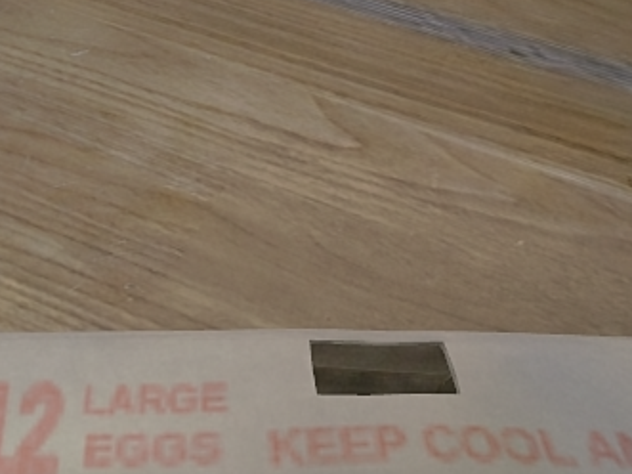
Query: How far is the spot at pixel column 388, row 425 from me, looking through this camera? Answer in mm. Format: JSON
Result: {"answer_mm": 100}
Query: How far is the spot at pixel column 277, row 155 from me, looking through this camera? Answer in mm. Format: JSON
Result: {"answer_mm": 319}
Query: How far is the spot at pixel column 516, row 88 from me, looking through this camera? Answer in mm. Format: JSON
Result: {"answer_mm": 359}
